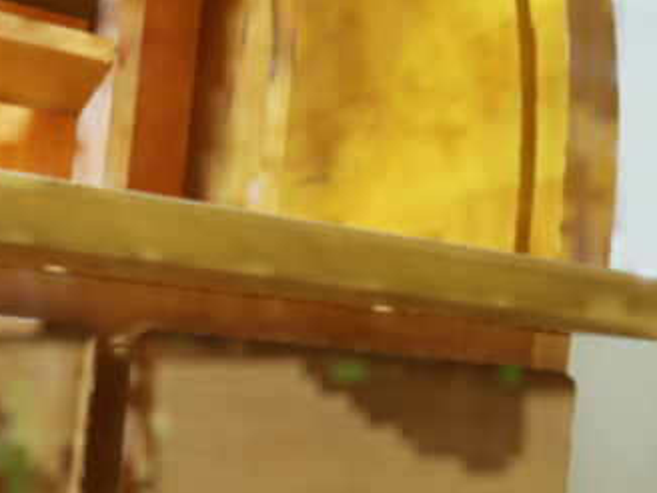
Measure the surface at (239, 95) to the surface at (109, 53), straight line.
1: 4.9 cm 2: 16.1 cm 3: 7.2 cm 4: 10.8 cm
4
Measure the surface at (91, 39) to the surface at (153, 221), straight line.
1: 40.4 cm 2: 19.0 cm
1
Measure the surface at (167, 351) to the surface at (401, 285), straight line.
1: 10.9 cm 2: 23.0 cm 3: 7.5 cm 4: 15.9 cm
3
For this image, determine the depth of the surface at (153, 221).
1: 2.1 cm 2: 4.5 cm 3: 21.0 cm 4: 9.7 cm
3
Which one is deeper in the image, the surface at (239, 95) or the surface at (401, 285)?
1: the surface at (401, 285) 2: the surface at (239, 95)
2
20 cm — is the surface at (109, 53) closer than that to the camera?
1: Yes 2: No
2
